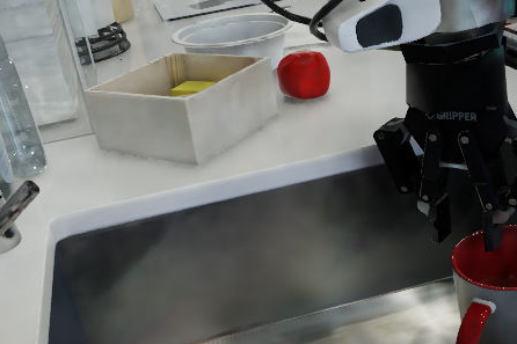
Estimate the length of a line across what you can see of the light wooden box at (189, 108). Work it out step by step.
Physical size ~ 19.0 cm
Endpoints: (86, 104), (278, 112)
Apparent size = sqrt((278 - 86)**2 + (112 - 104)**2) = 192 px
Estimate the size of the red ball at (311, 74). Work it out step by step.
Physical size ~ 5.8 cm
Endpoints: (277, 74), (330, 74)
Apparent size = 330 - 277 = 53 px
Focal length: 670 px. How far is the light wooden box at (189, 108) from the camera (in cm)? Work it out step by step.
Depth = focal length * physical size / apparent size = 670 * 19.0 / 192 = 66.3 cm
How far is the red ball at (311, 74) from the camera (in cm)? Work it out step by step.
Depth = focal length * physical size / apparent size = 670 * 5.8 / 53 = 73.3 cm
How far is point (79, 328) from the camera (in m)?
0.589
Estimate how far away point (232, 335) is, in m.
0.663
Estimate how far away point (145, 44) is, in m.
1.076
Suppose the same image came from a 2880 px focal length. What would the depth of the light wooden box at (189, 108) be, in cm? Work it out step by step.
Depth = focal length * physical size / apparent size = 2880 * 19.0 / 192 = 285.0 cm
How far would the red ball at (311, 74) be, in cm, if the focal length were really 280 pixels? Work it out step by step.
Depth = focal length * physical size / apparent size = 280 * 5.8 / 53 = 30.6 cm
